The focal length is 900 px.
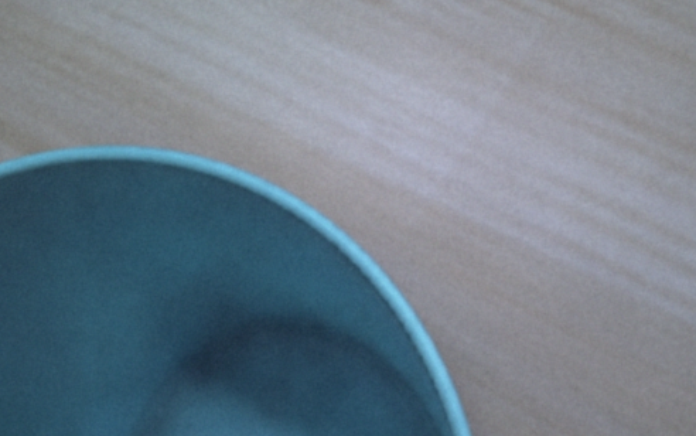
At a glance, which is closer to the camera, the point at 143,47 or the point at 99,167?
the point at 99,167

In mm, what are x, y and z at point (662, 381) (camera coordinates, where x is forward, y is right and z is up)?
(184, 65, -33)

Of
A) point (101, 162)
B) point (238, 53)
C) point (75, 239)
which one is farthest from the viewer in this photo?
point (238, 53)

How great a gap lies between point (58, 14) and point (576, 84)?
129 millimetres

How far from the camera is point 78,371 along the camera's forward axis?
0.17 meters

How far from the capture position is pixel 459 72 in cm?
20.7

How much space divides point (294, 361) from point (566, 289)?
6.0 cm

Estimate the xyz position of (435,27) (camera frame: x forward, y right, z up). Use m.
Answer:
(0.210, 0.020, 0.045)

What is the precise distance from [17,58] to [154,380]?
0.09 metres

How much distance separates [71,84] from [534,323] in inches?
4.92

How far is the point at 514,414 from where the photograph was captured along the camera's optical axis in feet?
0.62

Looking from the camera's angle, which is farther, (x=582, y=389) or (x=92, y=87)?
(x=92, y=87)

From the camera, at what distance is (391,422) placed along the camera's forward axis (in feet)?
0.62

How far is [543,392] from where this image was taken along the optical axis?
18.8cm

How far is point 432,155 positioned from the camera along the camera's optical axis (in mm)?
203

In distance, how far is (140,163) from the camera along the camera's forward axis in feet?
0.34

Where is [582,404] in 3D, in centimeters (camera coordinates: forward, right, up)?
(18.6, 4.8, -3.8)

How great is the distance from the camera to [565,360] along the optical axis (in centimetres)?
18.9

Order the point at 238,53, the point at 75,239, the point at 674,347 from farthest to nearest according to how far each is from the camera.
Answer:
the point at 238,53
the point at 674,347
the point at 75,239

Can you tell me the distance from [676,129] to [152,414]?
13.0 cm

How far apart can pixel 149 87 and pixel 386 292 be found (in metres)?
0.14

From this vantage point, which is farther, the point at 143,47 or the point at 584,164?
the point at 143,47

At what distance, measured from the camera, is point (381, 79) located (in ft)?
0.69
